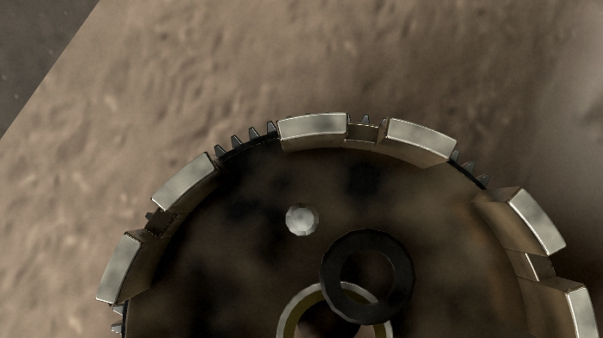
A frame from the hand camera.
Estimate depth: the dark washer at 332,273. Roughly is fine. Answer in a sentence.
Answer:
The depth of the dark washer at 332,273 is 0.15 m.
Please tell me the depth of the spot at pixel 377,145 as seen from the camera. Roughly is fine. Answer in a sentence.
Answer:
The distance from the camera to the spot at pixel 377,145 is 0.14 m.
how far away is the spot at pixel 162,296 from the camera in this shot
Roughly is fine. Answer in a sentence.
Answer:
The camera is separated from the spot at pixel 162,296 by 0.15 m.
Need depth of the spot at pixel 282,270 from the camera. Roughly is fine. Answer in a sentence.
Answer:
Looking through the camera, the spot at pixel 282,270 is about 0.15 m away.
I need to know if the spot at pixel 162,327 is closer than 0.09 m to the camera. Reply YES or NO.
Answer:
NO
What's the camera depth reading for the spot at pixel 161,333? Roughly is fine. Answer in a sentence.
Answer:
In camera coordinates, the spot at pixel 161,333 has a depth of 0.15 m.
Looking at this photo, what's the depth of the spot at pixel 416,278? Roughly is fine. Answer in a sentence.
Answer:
The spot at pixel 416,278 lies at roughly 0.15 m from the camera.
